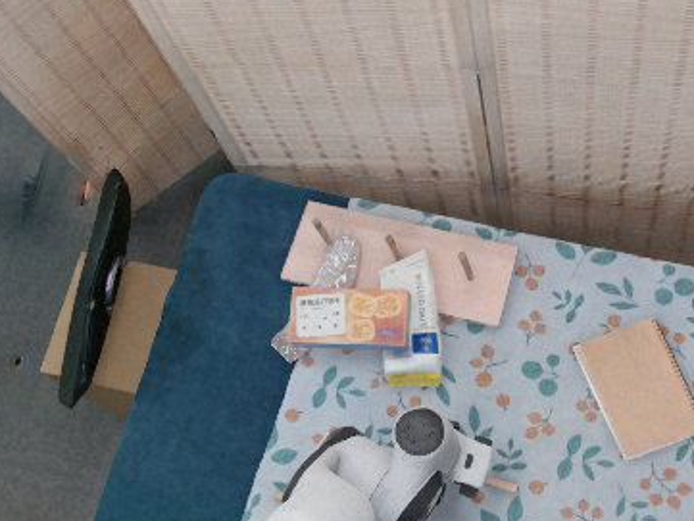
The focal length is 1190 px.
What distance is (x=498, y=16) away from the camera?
5.666 ft

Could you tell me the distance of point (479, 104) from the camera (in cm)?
200.3

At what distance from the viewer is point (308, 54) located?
187.3 centimetres

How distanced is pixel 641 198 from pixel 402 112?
1.750 feet

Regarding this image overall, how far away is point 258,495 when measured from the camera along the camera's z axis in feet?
6.693

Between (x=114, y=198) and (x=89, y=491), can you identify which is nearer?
(x=114, y=198)

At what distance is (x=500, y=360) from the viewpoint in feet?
6.692

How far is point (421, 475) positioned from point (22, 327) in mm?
1697

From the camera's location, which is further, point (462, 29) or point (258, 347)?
point (258, 347)

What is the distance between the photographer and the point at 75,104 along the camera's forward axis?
2.606m

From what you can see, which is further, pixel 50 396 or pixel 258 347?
pixel 50 396

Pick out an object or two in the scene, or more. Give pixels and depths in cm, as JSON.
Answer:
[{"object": "wooden board", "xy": [462, 258], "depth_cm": 196.6}, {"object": "clear plastic bag", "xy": [327, 275], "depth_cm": 210.5}, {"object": "brown spiral notebook", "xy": [639, 391], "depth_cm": 196.8}]

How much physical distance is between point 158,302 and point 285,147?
508mm

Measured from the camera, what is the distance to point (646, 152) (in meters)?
2.065

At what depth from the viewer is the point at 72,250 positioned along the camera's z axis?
10.180ft

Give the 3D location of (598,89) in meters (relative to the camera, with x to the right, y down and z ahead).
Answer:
(0.402, -0.273, 1.879)

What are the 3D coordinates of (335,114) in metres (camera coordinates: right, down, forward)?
(-0.020, -0.255, 2.067)

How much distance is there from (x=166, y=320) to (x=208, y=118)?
0.378 m
